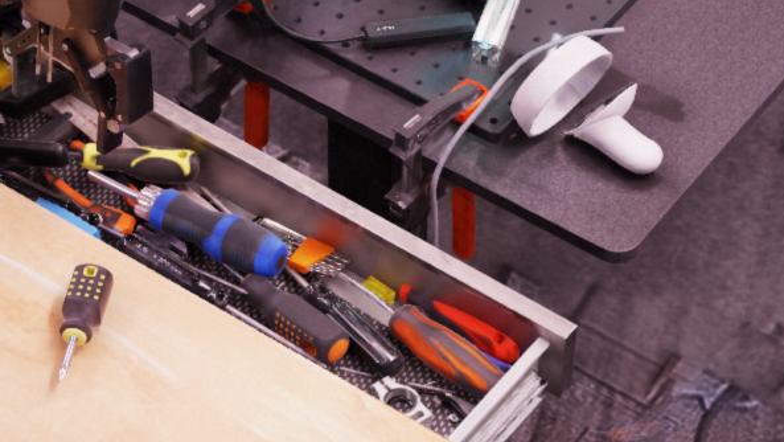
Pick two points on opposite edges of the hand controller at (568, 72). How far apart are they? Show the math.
Physical size ≈ 9.3 cm
Edges: (518, 124), (598, 43)
Size in pixels = √((598 - 518)² + (124 - 43)²) = 114 px
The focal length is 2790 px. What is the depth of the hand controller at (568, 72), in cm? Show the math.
Depth = focal length × physical size / size in pixels = 2790 × 9.3 / 114 = 227.6 cm
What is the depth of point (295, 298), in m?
2.162
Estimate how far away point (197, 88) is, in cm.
241.2
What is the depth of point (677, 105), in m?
2.360
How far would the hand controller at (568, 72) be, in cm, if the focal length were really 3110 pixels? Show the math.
Depth = focal length × physical size / size in pixels = 3110 × 9.3 / 114 = 253.7 cm
